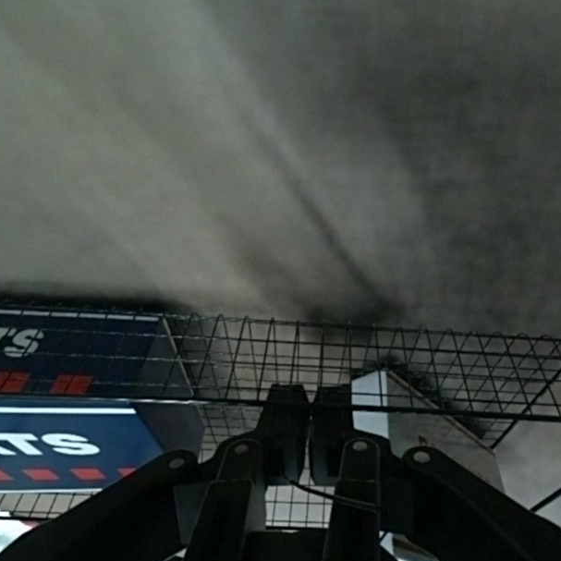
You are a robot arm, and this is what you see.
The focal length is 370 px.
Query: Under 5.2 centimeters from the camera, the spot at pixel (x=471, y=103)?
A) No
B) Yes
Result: A)
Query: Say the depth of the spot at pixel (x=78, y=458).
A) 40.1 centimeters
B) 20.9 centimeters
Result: B)
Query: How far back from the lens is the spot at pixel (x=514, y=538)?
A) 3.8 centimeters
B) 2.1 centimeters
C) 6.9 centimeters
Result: C)
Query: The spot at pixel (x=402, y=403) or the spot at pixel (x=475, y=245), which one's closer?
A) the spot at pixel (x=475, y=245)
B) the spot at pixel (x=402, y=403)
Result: A)
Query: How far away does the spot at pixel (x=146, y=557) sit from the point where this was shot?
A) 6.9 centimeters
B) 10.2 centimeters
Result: B)
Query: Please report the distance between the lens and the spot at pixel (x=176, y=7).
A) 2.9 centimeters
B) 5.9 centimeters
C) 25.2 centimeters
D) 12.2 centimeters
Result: D)
